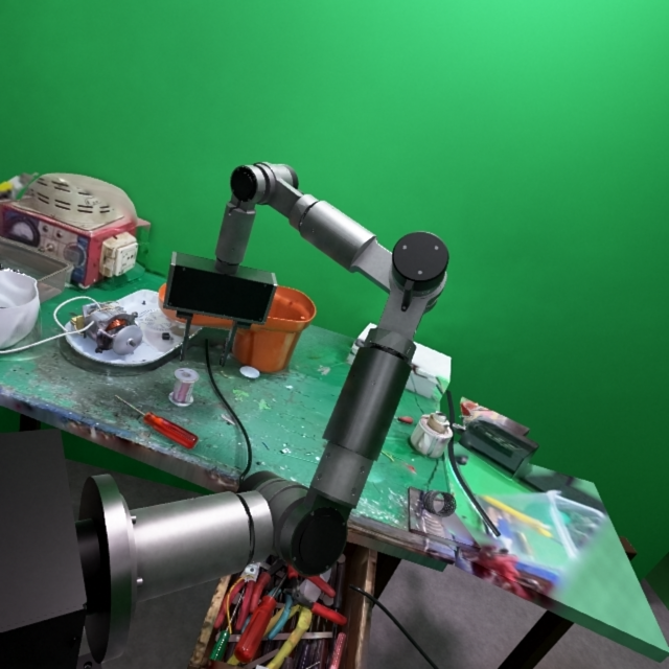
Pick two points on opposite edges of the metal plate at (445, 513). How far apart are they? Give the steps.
Actual size ≈ 7.7 cm
Edges: (438, 540), (451, 494)
Apparent size = √((451 − 438)² + (540 − 494)²) = 48 px
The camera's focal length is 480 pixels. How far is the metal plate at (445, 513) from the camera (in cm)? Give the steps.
Depth = focal length × actual size / apparent size = 480 × 7.7 / 48 = 77.0 cm
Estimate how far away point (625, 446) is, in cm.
145.6
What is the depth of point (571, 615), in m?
0.733
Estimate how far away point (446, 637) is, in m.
1.408
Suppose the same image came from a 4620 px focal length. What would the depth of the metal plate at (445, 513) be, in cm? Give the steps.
Depth = focal length × actual size / apparent size = 4620 × 7.7 / 48 = 741.1 cm
